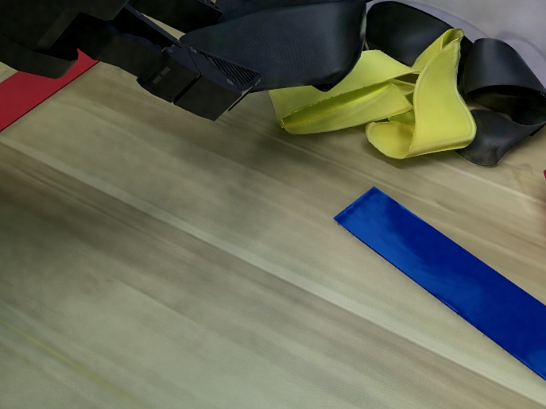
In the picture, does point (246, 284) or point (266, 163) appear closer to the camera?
point (246, 284)

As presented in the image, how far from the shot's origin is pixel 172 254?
433mm

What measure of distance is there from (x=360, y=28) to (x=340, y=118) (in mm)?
113

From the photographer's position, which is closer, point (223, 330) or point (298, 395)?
point (298, 395)

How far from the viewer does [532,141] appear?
0.528 m

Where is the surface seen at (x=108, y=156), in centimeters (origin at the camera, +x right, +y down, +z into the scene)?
(-13.4, -3.9, 49.6)

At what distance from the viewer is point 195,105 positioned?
34.5cm

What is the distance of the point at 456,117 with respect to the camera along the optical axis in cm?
49.6

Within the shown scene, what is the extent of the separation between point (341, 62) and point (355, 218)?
0.117m

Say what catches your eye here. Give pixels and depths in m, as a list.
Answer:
- black resistance band (494, 80): 0.530 m
- yellow resistance band (365, 89): 0.543 m

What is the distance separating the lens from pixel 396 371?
379mm

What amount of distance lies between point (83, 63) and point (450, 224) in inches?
14.40

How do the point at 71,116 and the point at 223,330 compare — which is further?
the point at 71,116

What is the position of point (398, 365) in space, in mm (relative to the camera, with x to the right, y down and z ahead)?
(80, 102, 382)

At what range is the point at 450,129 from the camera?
1.600ft

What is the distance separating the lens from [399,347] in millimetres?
391

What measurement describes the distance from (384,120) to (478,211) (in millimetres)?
122

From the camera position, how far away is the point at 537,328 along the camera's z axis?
0.401 meters
